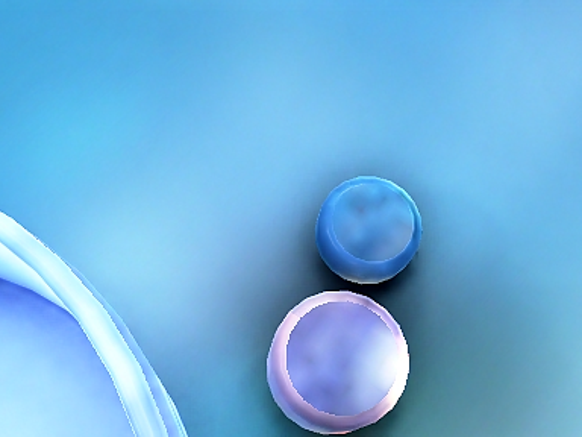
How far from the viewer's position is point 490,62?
0.765 feet

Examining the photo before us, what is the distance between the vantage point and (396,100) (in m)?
0.227

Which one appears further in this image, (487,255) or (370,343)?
(487,255)

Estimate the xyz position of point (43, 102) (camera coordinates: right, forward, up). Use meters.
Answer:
(-0.065, 0.218, 0.030)

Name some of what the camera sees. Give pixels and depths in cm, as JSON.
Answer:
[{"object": "small blue cap", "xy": [381, 232], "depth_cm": 20.0}]

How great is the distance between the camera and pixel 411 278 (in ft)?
0.697

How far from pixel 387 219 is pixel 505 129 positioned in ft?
0.167

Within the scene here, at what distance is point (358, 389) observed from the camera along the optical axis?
0.179 metres

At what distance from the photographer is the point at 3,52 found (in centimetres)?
22.1

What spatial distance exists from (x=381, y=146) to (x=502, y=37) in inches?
1.99

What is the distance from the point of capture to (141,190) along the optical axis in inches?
8.40

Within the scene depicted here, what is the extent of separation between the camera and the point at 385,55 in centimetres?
23.1

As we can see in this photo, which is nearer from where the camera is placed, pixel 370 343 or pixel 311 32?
pixel 370 343

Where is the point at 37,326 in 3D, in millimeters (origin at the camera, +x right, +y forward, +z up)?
(-52, 172, -22)

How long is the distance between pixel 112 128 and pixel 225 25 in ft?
0.140

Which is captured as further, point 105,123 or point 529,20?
point 529,20

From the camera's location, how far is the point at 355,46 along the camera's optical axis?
231 millimetres
